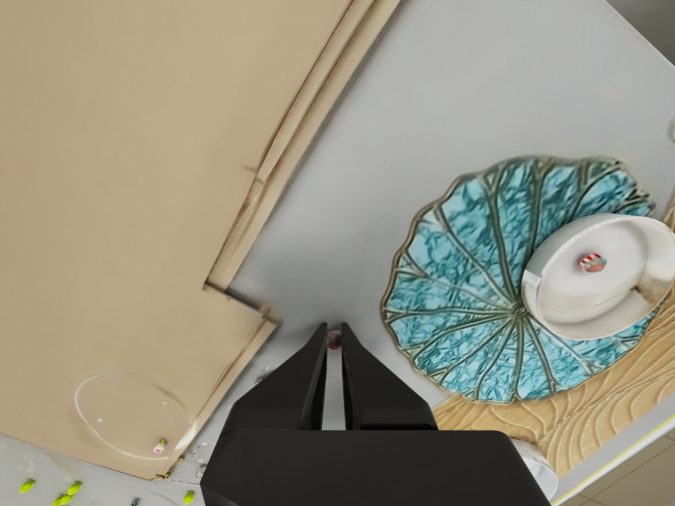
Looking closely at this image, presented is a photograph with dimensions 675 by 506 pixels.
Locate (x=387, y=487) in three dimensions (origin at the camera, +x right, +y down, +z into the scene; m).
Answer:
(0.010, 0.047, 0.052)

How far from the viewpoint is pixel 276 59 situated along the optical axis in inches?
3.47

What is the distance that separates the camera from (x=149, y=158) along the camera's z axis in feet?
0.335

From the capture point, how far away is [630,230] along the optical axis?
12.3 cm

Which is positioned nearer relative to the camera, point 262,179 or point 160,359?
point 262,179

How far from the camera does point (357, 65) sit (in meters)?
0.093

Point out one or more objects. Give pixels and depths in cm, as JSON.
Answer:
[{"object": "shallow oval container", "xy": [633, 266], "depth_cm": 13.1}, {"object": "flat carton", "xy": [292, 126], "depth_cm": 10.0}, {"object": "flat cardboard", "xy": [258, 215], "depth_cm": 11.7}]

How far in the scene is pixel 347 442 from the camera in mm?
58

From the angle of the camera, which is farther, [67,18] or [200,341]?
[200,341]

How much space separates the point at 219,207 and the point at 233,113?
0.042 m

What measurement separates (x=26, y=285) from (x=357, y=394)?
0.597ft

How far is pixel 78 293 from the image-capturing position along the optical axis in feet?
0.422

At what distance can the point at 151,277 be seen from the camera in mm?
125

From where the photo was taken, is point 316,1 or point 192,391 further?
point 192,391

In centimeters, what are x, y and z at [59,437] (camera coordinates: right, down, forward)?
(-19.3, 12.5, 17.3)

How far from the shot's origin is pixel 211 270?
12.9cm

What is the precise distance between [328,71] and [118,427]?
0.254 meters

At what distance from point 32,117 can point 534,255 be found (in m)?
0.243
